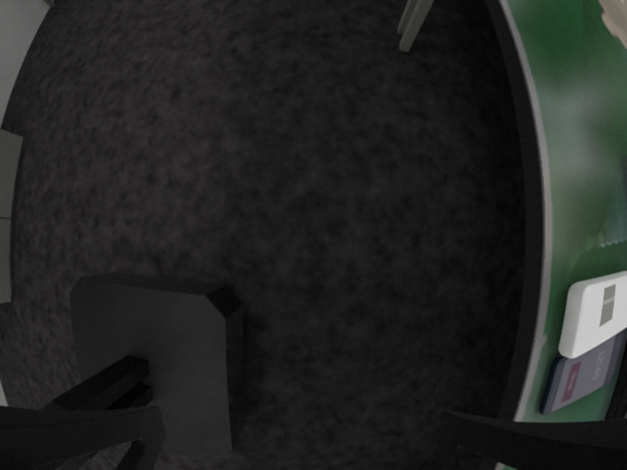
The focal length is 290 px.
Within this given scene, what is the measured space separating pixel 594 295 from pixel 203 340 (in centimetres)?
84.3

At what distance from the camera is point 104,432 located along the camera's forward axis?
50 millimetres

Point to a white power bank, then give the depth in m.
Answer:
(590, 328), 0.199 m

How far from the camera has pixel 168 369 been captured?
2.415 feet

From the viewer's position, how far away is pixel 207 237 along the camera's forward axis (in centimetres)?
98.8

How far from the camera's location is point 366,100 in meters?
1.003

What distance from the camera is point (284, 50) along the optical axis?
3.308 feet

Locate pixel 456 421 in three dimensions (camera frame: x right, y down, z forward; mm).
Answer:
(44, 58, 70)

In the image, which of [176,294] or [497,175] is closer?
[176,294]

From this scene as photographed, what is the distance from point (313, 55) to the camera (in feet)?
3.306

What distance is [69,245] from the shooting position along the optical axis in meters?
0.985

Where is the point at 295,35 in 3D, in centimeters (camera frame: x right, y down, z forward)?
(-7.6, -82.9, 101.1)

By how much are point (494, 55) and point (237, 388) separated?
1.772 m

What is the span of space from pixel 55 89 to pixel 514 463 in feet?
6.428

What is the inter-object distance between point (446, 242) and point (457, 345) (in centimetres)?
40.8

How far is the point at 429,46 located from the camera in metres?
1.012

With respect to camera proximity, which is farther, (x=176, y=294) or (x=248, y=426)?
(x=248, y=426)

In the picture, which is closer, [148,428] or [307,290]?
[148,428]
